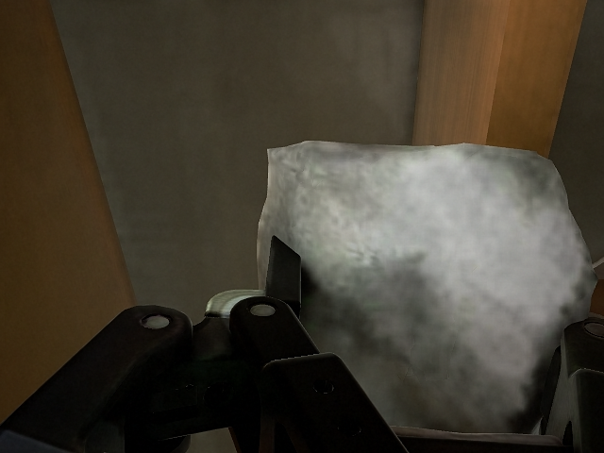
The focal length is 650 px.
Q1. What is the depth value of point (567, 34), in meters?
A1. About 0.205 m

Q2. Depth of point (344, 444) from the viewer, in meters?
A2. About 0.080 m

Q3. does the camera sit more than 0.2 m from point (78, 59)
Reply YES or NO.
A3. YES

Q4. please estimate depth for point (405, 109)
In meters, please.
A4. About 0.424 m

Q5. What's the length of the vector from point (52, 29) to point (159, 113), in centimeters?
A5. About 23.2 cm

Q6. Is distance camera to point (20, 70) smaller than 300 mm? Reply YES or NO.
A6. YES

